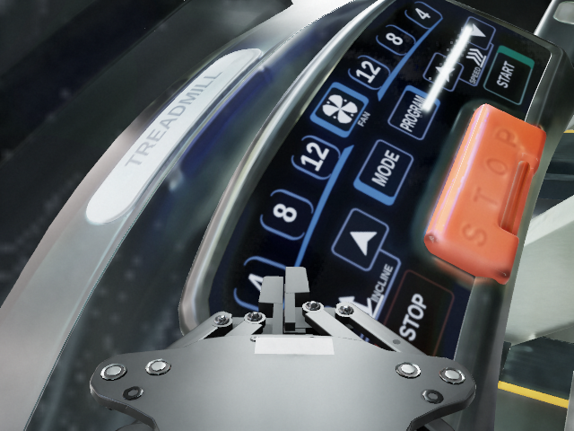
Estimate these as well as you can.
**Question:** What's the depth to the red emergency stop key near [490, 177]?
[1] 14.9 centimetres
[2] 94.2 centimetres
[3] 51.0 centimetres
[4] 27.6 centimetres
**Answer:** [4]

**Question:** What's the depth to the spot at [189, 9]?
[1] 30.0 centimetres
[2] 47.8 centimetres
**Answer:** [2]

**Question:** What's the depth to the spot at [99, 268]?
[1] 9.8 centimetres
[2] 20.3 centimetres
[3] 14.1 centimetres
[4] 29.2 centimetres
**Answer:** [4]

**Question:** What's the depth to the spot at [133, 285]?
[1] 29.4 centimetres
[2] 267.1 centimetres
[3] 61.4 centimetres
[4] 128.1 centimetres
**Answer:** [1]

**Question:** What's the depth to the spot at [376, 223]?
[1] 25.6 centimetres
[2] 16.6 centimetres
**Answer:** [1]

